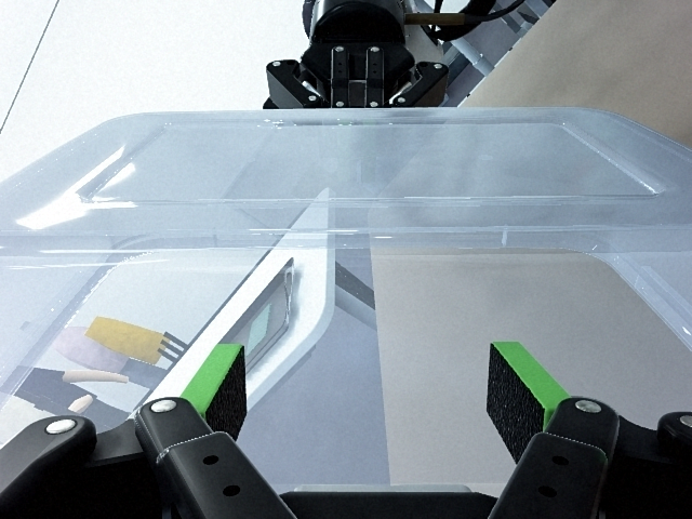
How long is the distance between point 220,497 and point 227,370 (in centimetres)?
6.2

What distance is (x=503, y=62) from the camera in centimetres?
71.9

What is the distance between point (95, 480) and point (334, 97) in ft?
0.910

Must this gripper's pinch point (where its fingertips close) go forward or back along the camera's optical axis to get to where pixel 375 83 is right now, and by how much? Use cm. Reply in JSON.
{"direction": "forward", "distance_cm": 17.4}

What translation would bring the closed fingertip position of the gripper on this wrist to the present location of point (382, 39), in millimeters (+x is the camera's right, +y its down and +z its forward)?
(21, -197, 211)

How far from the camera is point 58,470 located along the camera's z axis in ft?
0.296

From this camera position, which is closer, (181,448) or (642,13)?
(181,448)

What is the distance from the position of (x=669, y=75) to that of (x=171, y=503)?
0.484 metres

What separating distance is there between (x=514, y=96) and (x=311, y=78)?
357mm

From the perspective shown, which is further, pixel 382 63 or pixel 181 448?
pixel 382 63

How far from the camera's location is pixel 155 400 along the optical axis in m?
0.107

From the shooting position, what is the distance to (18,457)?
8.8cm

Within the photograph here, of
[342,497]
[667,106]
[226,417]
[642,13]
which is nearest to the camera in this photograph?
[342,497]

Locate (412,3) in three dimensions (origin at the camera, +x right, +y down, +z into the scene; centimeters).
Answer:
(5.7, -21.9, 42.7)

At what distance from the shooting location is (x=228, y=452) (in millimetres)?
81

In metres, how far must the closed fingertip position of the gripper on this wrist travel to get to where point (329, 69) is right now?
0.254

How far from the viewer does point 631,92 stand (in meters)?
0.440

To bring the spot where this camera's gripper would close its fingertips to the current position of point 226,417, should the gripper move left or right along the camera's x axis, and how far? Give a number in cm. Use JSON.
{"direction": "left", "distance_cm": 3.7}

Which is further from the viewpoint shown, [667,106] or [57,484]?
[667,106]

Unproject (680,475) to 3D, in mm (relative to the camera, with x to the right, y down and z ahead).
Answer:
(64, 41, 95)

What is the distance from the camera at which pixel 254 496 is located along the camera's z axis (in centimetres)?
7.0

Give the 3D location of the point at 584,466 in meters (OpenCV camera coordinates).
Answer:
(0.037, 0.032, 0.077)

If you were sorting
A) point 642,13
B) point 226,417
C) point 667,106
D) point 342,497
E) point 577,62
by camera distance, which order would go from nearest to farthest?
1. point 342,497
2. point 226,417
3. point 667,106
4. point 642,13
5. point 577,62

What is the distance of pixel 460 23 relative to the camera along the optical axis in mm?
405

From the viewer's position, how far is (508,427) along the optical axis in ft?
0.431

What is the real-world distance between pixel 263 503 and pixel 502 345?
0.312ft
